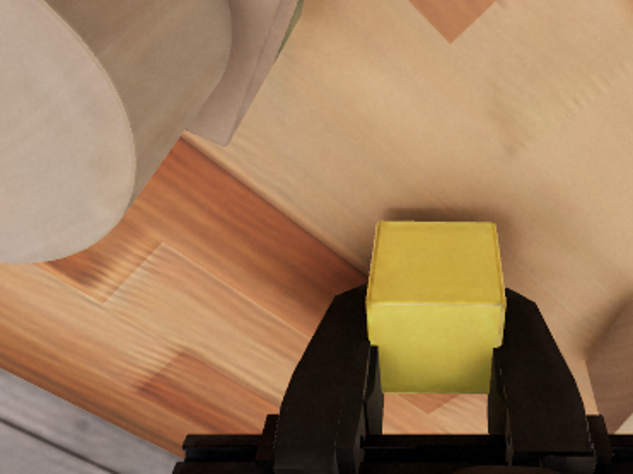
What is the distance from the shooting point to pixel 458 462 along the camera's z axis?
0.117 m

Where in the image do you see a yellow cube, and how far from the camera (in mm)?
(408, 319), 130 mm

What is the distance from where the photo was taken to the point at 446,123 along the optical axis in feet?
0.466

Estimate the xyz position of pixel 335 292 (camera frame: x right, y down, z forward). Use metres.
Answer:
(0.006, 0.015, 0.177)

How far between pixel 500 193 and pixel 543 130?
19mm

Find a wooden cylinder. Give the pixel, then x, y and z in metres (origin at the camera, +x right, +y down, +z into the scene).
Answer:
(67,52), at (-0.017, -0.013, 0.049)

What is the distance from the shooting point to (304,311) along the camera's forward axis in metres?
0.183

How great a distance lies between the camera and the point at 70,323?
0.651ft

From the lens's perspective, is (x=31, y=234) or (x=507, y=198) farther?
(x=507, y=198)

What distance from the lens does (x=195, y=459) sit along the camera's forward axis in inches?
5.17

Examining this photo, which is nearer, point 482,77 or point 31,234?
point 31,234

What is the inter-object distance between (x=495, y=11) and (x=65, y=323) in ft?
0.486

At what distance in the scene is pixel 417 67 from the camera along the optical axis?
136 millimetres

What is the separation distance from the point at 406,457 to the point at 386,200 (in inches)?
2.46

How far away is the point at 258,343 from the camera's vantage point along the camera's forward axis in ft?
0.634

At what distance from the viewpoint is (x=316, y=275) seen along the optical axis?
0.572 ft

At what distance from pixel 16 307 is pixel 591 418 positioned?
0.160 meters

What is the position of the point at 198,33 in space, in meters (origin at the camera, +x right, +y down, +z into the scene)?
(-0.011, -0.020, 0.066)
